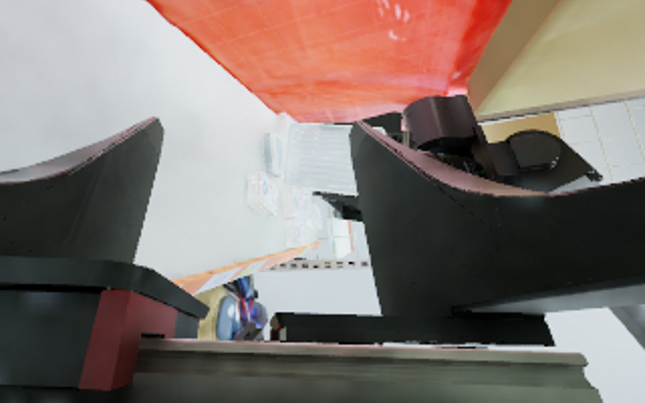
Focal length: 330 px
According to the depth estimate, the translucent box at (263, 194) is fifty-four centimetres from the camera.
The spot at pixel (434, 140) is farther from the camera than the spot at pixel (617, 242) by thirty-five centimetres.
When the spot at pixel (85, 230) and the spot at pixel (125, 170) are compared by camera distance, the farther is the spot at pixel (125, 170).
